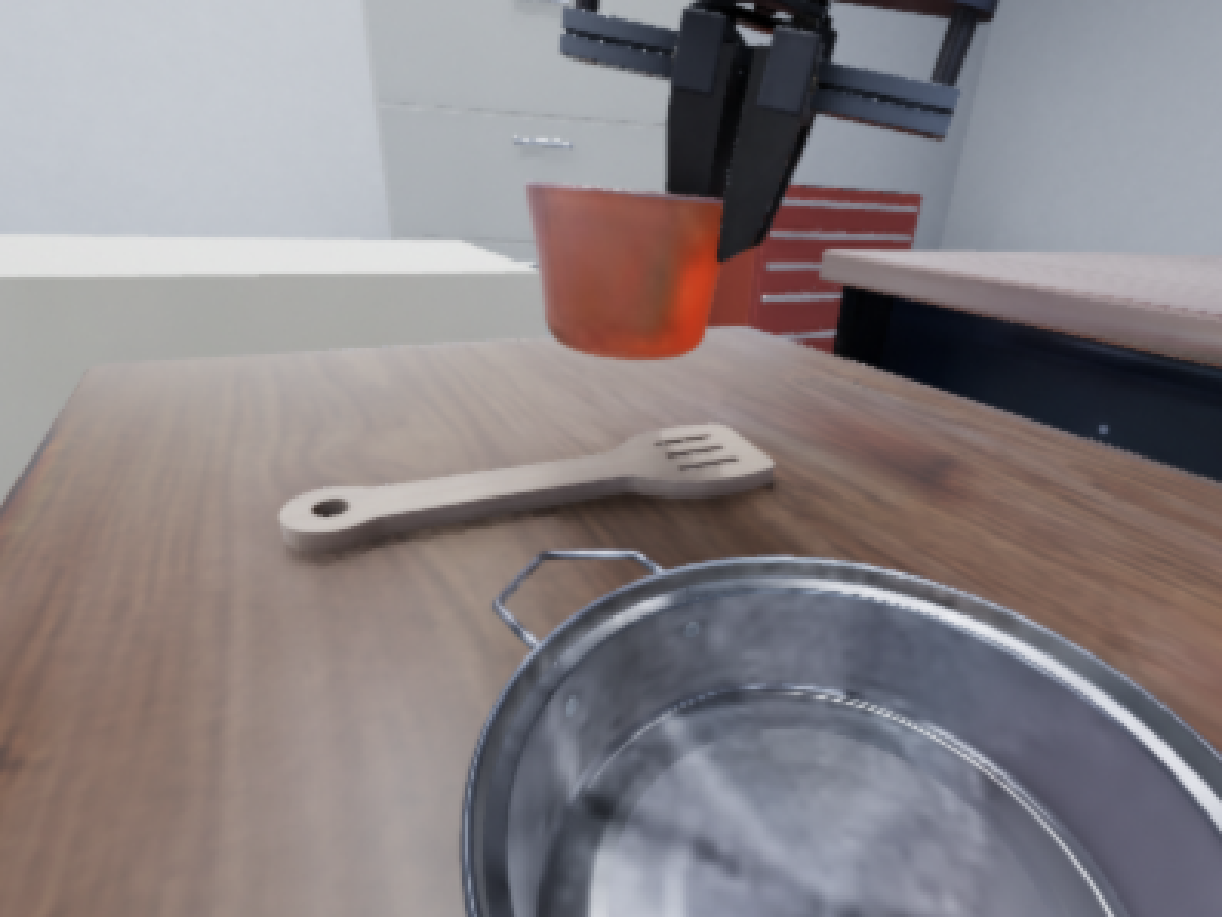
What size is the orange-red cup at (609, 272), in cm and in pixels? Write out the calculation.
Actual size ≈ 4.9 cm
Edge pixels: (538, 266), (716, 282)
Apparent size = √((716 − 538)² + (282 − 266)²) = 179 px
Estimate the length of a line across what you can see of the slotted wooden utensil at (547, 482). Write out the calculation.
Actual size ≈ 15.1 cm
Edge pixels: (280, 522), (760, 452)
Apparent size = √((760 − 280)² + (522 − 452)²) = 485 px
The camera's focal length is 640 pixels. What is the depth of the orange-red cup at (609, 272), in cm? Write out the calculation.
Depth = focal length × actual size / apparent size = 640 × 4.9 / 179 = 17.5 cm
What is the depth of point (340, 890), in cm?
9.3
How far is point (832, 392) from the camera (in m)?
0.344
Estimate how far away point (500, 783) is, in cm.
8.1
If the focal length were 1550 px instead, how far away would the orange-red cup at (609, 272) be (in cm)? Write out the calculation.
Depth = focal length × actual size / apparent size = 1550 × 4.9 / 179 = 42.4 cm
